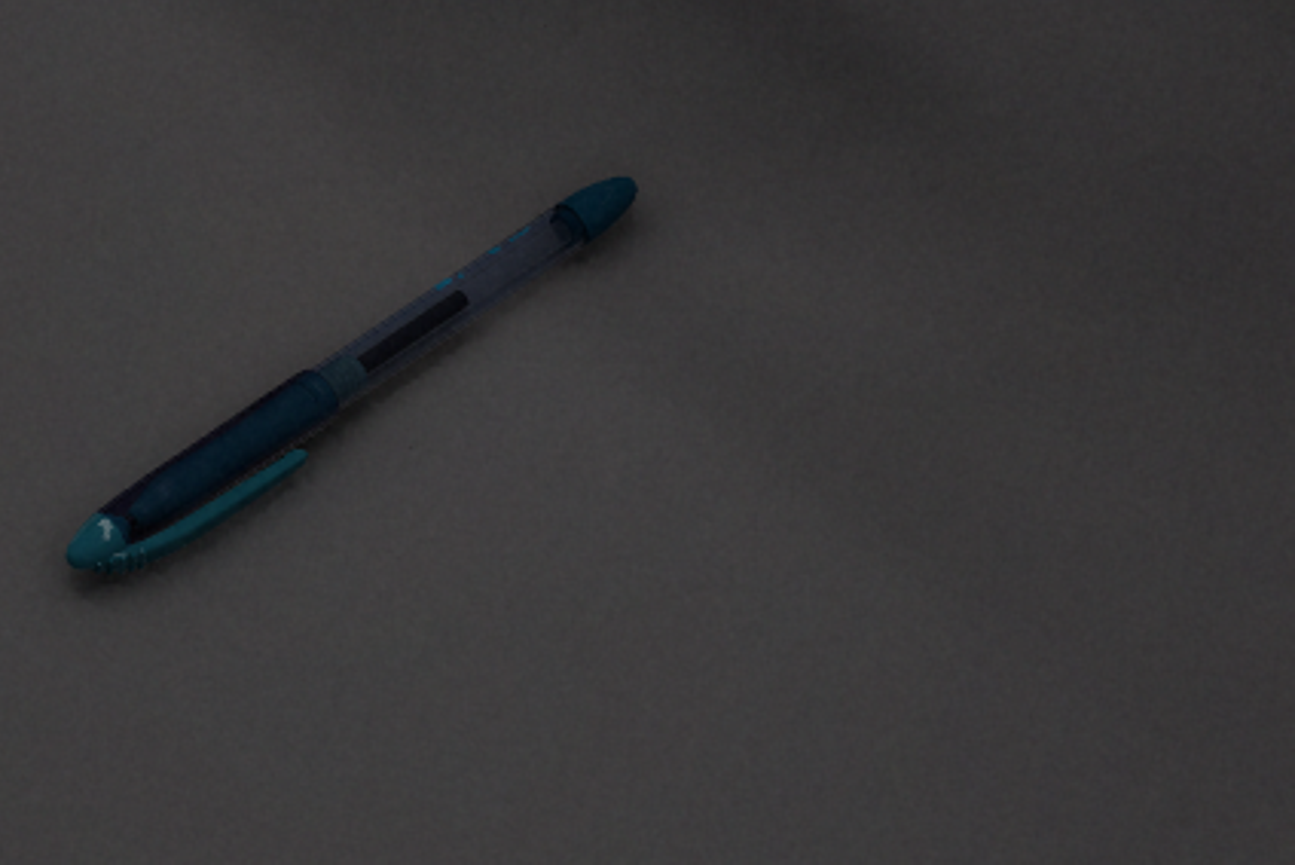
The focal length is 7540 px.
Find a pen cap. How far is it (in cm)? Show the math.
Position in the image: (157, 505)
Edges: (183, 451), (228, 518)
Apparent size = √((228 − 183)² + (518 − 451)²) = 81 px
Physical size ≈ 1.6 cm
Depth = focal length × physical size / apparent size = 7540 × 1.6 / 81 = 148.9 cm
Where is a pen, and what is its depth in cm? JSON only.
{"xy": [371, 353], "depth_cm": 151.5}
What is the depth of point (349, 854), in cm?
142.6
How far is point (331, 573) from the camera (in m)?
1.484
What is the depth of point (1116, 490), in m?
1.482
